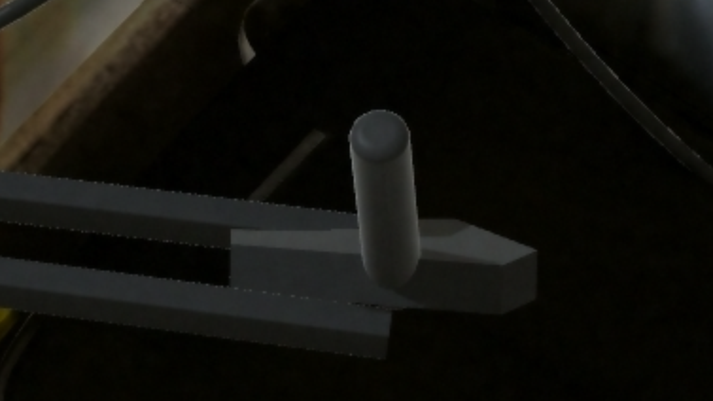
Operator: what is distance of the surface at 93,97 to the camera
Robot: ~2.54 meters
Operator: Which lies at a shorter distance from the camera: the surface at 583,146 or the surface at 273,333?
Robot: the surface at 273,333
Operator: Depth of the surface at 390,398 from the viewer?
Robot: ~2.16 meters
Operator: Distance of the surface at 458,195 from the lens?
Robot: ~2.21 meters
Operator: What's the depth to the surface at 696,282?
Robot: ~2.19 meters
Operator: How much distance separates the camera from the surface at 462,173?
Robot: ~2.21 meters
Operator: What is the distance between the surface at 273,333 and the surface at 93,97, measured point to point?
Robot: ~1.38 meters
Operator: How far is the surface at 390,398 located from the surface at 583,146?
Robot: ~0.14 meters
